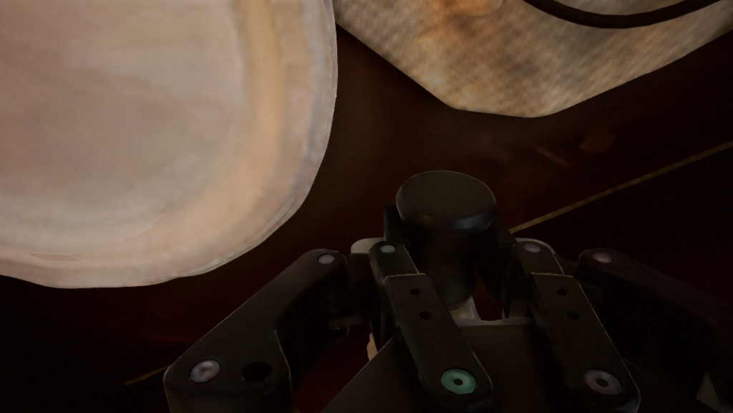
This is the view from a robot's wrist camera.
depth gap the spot at 363,163 vs the black cord at pixel 658,13	110 mm
measured depth of the spot at 687,125	211 mm
the spot at 105,36 depth estimate	161 mm
the spot at 407,69 observed depth	174 mm
camera depth of the spot at 34,44	163 mm
camera depth of the spot at 580,143	216 mm
the spot at 233,149 camera range	193 mm
